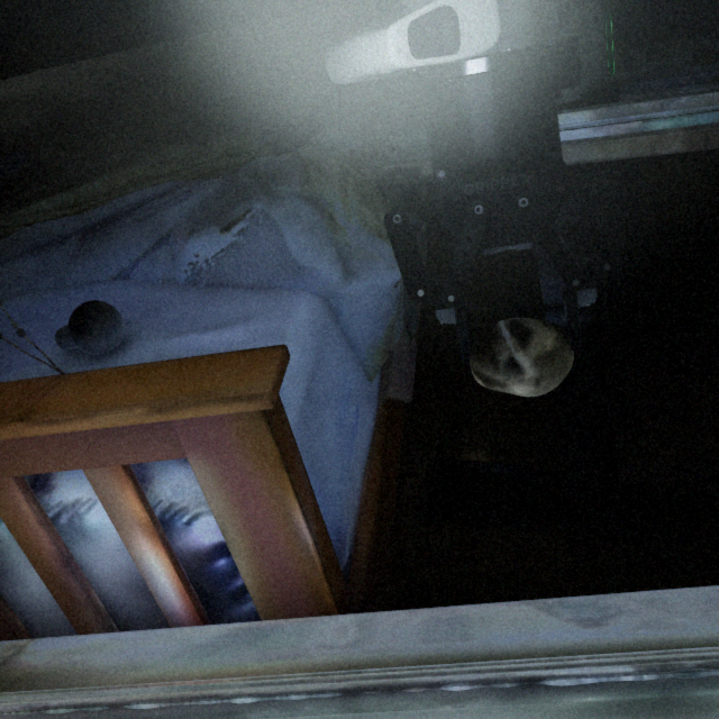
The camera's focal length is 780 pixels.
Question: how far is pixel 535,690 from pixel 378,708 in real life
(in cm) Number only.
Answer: 10.3

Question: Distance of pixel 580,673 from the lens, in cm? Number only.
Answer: 49.5

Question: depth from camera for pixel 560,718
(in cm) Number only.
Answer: 49.9

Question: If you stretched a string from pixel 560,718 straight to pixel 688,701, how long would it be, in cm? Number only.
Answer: 7.8

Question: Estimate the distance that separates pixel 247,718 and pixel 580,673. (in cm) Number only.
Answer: 22.3

